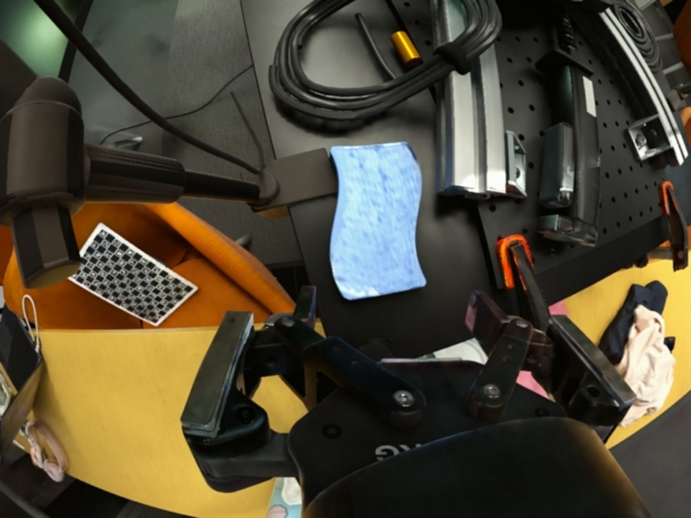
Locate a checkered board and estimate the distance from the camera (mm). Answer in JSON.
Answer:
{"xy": [123, 276], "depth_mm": 575}

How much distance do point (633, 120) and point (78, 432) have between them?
3.786 feet

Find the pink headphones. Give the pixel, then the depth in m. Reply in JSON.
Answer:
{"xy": [57, 441], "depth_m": 0.431}

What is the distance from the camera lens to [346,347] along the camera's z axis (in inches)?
3.65

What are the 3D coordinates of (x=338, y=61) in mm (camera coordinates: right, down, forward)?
(-6, -170, 221)

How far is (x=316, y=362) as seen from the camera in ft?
0.295

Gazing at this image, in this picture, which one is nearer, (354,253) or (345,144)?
(354,253)

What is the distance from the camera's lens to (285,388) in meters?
0.415

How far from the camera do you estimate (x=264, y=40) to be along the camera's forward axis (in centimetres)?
21.9

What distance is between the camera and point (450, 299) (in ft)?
0.759

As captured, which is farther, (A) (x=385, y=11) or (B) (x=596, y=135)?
(A) (x=385, y=11)

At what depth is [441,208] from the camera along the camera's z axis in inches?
8.96

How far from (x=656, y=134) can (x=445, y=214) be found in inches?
11.28

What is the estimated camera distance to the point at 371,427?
2.72 inches

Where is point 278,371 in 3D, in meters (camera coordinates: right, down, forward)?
(-0.027, 0.045, 0.112)

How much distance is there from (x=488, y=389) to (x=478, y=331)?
77 millimetres

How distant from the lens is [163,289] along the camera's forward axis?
65.0 cm

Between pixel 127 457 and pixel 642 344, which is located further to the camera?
pixel 127 457

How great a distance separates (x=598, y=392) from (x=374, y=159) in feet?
0.621
